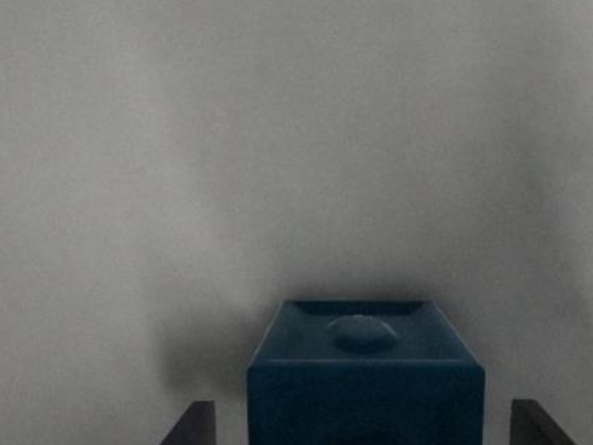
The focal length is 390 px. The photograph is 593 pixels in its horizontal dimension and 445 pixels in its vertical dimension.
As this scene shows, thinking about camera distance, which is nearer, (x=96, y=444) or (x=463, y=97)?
(x=463, y=97)

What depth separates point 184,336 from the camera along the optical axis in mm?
148

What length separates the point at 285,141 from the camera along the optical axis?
13.5 cm

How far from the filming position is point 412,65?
0.127 m

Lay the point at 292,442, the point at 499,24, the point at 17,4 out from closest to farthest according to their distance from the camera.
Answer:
1. the point at 292,442
2. the point at 499,24
3. the point at 17,4

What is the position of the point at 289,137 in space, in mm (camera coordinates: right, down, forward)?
(-2, -29, 135)

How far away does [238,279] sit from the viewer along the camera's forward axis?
0.468 feet

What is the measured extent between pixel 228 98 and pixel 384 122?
0.175 ft

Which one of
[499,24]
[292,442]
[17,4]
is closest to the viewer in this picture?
[292,442]

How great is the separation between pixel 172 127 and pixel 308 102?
0.047 metres

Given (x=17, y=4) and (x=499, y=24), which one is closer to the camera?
(x=499, y=24)

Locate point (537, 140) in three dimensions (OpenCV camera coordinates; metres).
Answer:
(0.082, -0.028, 0.124)

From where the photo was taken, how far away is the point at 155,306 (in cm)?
14.8

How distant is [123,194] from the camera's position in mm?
145

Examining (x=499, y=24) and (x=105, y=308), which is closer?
(x=499, y=24)

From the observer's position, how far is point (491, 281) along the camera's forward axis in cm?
13.1

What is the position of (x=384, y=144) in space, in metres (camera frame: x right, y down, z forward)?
(0.031, -0.027, 0.131)

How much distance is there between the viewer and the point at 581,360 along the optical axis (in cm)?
12.9

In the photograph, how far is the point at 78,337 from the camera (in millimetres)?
153

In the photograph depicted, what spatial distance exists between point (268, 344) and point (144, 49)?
10.5 cm

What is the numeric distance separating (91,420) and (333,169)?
0.129 m

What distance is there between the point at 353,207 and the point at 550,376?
0.316 ft

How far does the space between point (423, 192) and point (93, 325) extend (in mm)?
127
